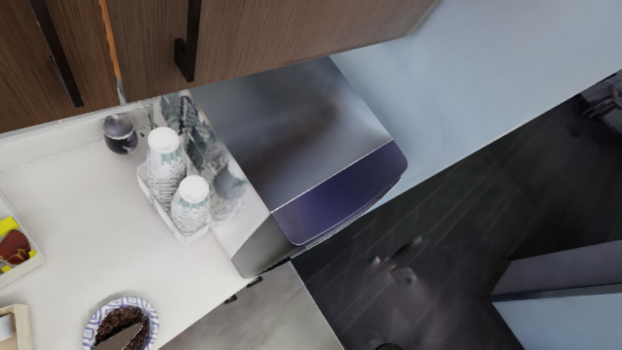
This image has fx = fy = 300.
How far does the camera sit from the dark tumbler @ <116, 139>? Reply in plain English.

The dark tumbler @ <116, 139> has a depth from the camera of 805 mm.

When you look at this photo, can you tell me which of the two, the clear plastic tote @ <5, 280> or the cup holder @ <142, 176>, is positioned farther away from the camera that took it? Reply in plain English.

Out of the clear plastic tote @ <5, 280> and the cup holder @ <142, 176>, the one further from the camera is the cup holder.

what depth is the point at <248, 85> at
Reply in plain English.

Looking through the camera, the point at <248, 85> is about 626 mm away.

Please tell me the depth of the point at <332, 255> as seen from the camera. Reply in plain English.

The scene depth at the point at <332, 255> is 1970 mm.

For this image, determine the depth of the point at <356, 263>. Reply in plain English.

From the viewpoint of this photo, the point at <356, 263> is 2009 mm away.

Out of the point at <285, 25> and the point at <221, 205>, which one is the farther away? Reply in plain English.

Of the point at <285, 25> and the point at <221, 205>, the more distant from the viewpoint is the point at <221, 205>.

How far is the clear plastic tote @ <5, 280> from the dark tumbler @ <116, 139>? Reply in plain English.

The direct distance between the clear plastic tote @ <5, 280> and the dark tumbler @ <116, 139> works out to 387 mm.

